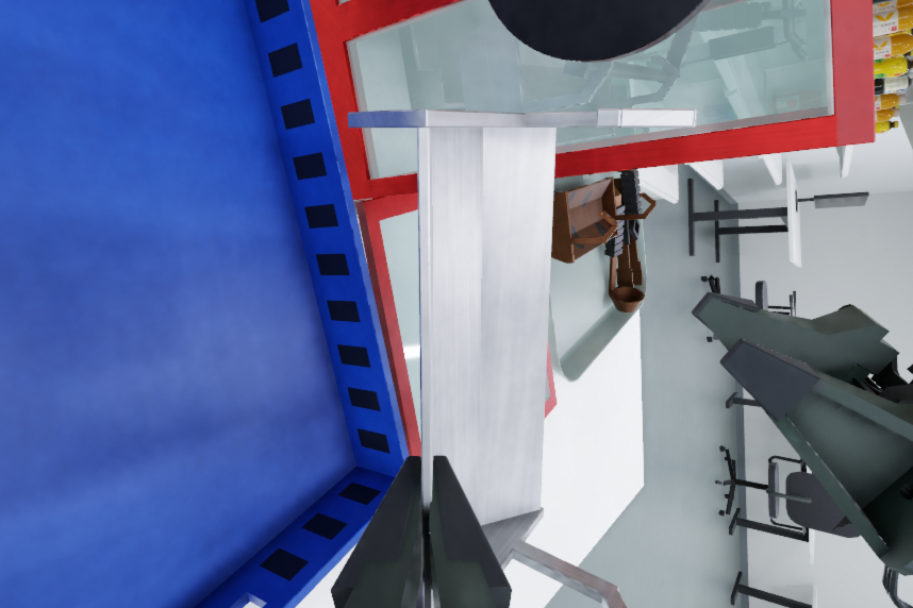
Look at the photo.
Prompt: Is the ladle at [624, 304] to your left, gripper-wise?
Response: no

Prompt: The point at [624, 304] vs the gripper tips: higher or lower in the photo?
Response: higher

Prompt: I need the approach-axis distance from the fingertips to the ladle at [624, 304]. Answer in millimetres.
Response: 326 mm

